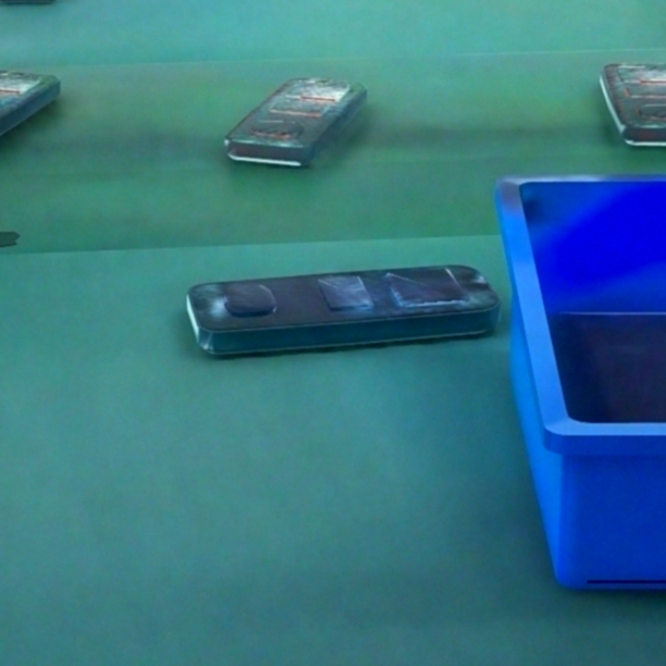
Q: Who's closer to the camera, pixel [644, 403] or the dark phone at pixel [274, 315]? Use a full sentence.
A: Of pixel [644, 403] and the dark phone at pixel [274, 315], the shallower in depth is pixel [644, 403].
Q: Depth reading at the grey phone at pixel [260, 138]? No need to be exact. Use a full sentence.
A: In this image, the depth of the grey phone at pixel [260, 138] is roughly 87 centimetres.
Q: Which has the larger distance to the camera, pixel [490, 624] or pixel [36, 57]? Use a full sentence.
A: When pixel [490, 624] and pixel [36, 57] are compared by camera distance, the farther is pixel [36, 57].
